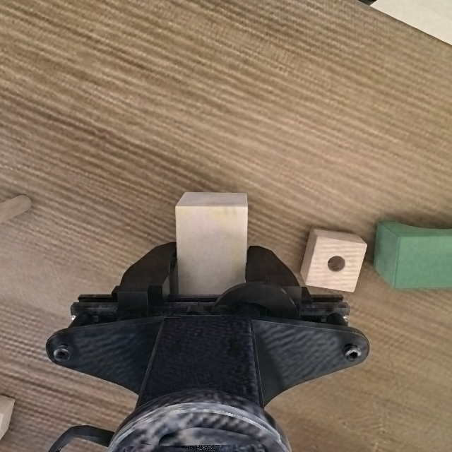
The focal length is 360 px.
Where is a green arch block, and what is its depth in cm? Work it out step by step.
Pixel: (424, 256)
Edge pixels: (412, 226), (412, 288)
Span in pixels = 288 - 226 = 62 px
Actual span ~ 3.3 cm
Depth = focal length * actual span / span in pixels = 360 * 3.3 / 62 = 19.2 cm
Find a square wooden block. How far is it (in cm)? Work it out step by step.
Pixel: (329, 256)
Edge pixels: (326, 288), (340, 231)
Span in pixels = sqrt((340 - 326)**2 + (288 - 231)**2) = 59 px
Actual span ~ 3.4 cm
Depth = focal length * actual span / span in pixels = 360 * 3.4 / 59 = 20.7 cm
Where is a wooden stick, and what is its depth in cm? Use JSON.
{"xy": [25, 202], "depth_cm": 20.9}
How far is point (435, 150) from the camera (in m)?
0.202
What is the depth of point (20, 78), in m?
0.194
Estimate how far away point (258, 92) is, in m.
0.194
